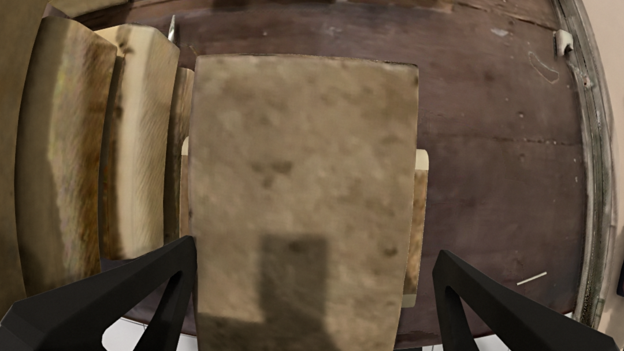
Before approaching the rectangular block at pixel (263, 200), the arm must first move two centimetres to the left and two centimetres up.
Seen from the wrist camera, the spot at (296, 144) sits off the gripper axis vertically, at four centimetres up.
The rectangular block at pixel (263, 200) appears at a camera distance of eleven centimetres.
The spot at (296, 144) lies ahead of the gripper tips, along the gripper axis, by two centimetres.
